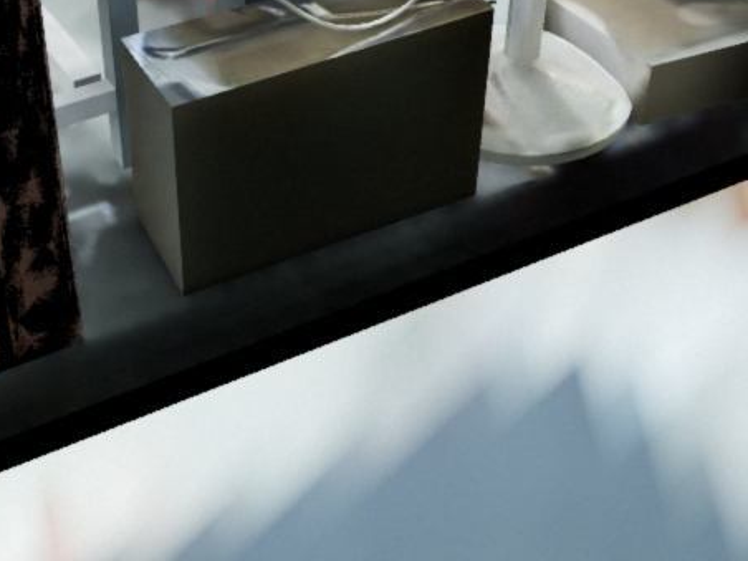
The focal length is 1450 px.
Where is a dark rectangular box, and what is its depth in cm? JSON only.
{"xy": [260, 181], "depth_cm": 172.5}
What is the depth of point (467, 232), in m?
1.856
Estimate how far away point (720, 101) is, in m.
2.051
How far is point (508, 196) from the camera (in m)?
1.911
